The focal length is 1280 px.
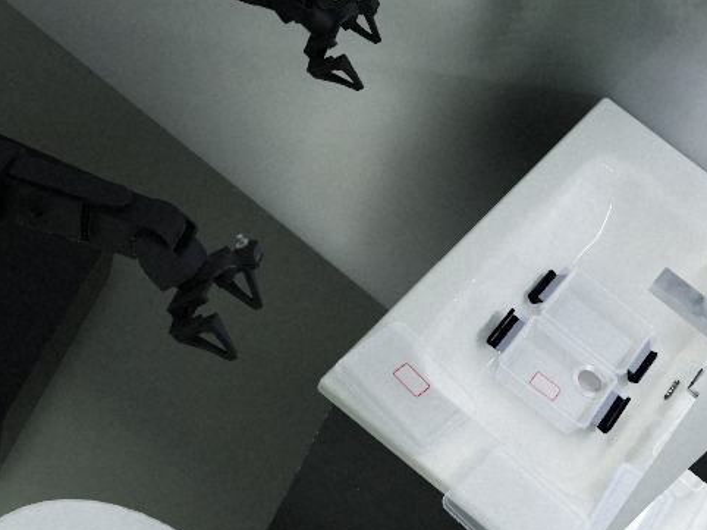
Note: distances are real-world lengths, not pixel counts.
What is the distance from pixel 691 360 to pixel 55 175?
0.950m

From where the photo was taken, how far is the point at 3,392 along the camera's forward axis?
7.048ft

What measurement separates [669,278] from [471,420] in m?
0.342

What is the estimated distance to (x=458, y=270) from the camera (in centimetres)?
179.9

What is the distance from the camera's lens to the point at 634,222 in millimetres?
2041

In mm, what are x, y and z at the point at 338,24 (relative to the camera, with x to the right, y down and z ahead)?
(-22, -362, 1951)

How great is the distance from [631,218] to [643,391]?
0.288 m

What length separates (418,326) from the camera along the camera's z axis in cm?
172.3

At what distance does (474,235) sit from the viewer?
6.057 ft

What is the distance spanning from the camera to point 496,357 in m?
1.895

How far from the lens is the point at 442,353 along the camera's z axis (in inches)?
70.58

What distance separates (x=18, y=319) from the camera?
2.237 meters

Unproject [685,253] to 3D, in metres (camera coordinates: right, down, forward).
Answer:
(0.528, -0.019, 2.019)

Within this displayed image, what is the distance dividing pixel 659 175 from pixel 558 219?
0.189 metres
